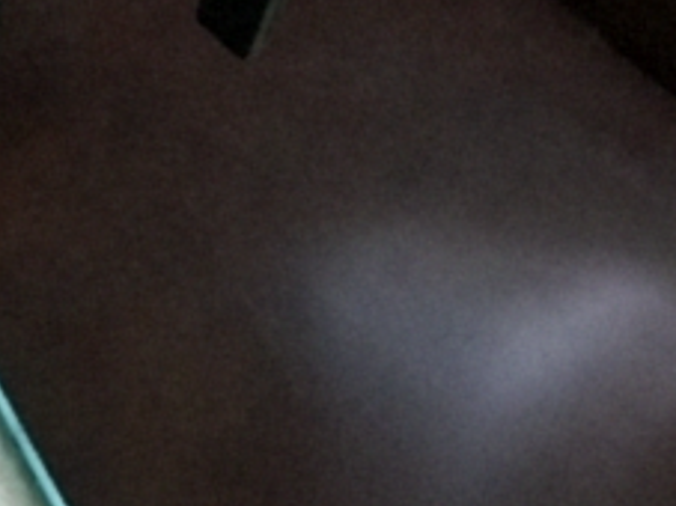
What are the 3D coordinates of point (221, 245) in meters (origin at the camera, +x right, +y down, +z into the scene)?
(-0.055, -0.003, 0.566)

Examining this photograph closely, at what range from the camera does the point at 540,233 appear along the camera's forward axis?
2.002 ft

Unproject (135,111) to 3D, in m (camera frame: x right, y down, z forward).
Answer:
(-0.107, -0.074, 0.620)

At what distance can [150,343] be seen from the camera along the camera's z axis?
53.3cm

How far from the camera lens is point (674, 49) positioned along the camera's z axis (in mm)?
833

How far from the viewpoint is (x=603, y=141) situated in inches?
26.63

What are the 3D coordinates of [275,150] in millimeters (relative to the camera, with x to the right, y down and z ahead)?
(-32, -53, 612)

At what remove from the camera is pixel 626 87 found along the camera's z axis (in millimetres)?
759

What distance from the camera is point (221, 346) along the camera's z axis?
53.5cm

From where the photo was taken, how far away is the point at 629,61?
84.9 centimetres

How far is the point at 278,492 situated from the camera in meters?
0.50

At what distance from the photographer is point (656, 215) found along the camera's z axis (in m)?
0.64
